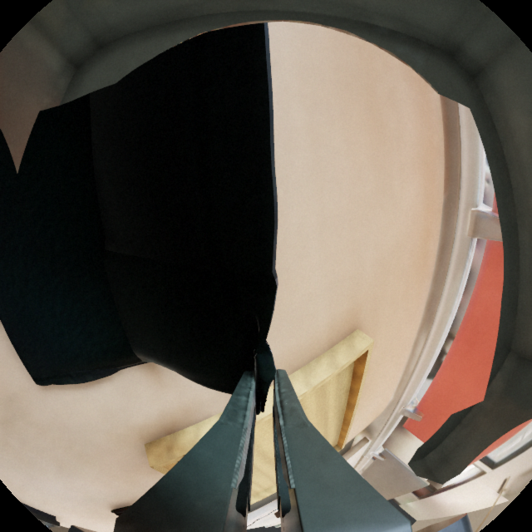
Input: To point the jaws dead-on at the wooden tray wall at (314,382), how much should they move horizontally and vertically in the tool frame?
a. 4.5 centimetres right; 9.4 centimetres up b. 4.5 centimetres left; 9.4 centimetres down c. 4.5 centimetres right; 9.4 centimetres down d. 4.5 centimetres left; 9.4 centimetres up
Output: c. 4.5 centimetres right; 9.4 centimetres down
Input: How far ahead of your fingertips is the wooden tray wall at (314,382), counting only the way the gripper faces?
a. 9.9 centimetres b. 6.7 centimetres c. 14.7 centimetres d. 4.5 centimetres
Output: b. 6.7 centimetres
